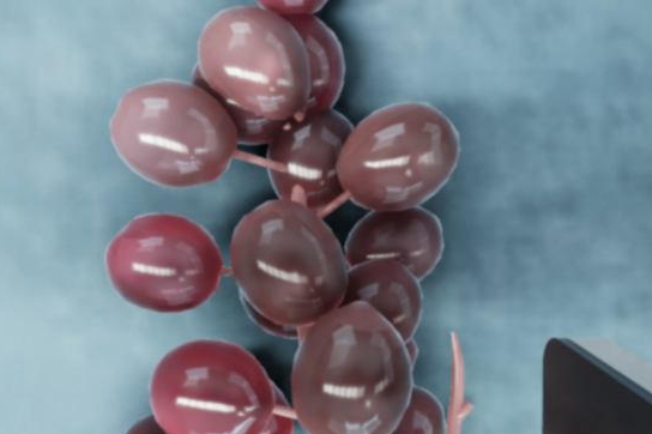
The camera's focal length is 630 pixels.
Q: How do I reposition the tool tip sideways and up or down so it's aimed at the dark red grapes at column 282, row 261 (centimeters)?
A: Right: 0.4 centimetres, up: 1.9 centimetres.
Q: How do I reposition the tool tip sideways and up or down so it's aimed at pixel column 454, row 38 (centimeters)?
A: Right: 4.1 centimetres, up: 6.1 centimetres.
Q: How far to go forward till I'm level with the dark red grapes at column 282, row 261 (centimeters)?
A: 0.6 centimetres.
Q: How far into the scene is pixel column 454, row 38, counting from the camera (centimeters)?
A: 13.6 centimetres.
